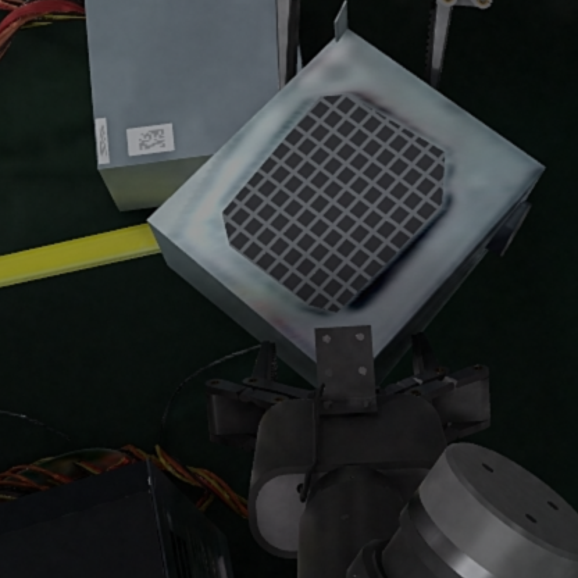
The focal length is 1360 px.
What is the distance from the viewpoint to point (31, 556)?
0.549m

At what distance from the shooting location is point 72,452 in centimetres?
89.9

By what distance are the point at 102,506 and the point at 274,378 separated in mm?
199

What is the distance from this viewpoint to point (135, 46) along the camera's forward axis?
0.901 meters

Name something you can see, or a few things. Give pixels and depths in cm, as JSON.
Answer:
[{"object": "light grey power supply", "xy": [253, 234], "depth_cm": 74.8}]

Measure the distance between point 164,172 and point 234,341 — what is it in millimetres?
126

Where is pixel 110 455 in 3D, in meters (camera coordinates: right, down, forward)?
(-0.117, 0.109, 0.894)

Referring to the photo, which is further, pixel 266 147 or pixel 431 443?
pixel 266 147

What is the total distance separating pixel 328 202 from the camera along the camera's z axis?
751 millimetres

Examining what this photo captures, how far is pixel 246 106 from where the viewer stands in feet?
2.905

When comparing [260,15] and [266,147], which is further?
[260,15]

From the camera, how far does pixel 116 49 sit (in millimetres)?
901

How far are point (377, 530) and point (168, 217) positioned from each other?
0.920 feet

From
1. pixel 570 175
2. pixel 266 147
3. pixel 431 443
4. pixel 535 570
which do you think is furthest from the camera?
pixel 570 175

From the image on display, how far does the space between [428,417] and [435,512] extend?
0.718 feet

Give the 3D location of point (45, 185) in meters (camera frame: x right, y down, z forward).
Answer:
(-0.175, -0.074, 0.970)

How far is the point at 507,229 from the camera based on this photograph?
0.767 metres

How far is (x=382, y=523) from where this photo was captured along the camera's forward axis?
53.4cm
